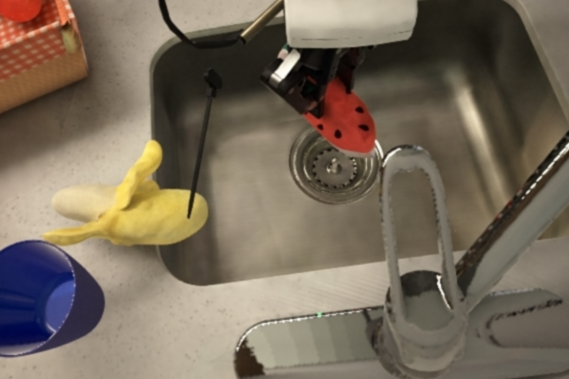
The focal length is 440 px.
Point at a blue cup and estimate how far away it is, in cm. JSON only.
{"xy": [8, 294], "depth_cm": 33.3}
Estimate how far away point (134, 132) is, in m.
0.428
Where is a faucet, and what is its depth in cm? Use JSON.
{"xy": [536, 345], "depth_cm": 31.3}
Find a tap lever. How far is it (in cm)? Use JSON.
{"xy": [412, 325], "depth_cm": 24.3}
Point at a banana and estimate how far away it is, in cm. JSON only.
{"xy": [128, 217], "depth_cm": 33.8}
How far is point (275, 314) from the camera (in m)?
0.351
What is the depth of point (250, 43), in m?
0.499
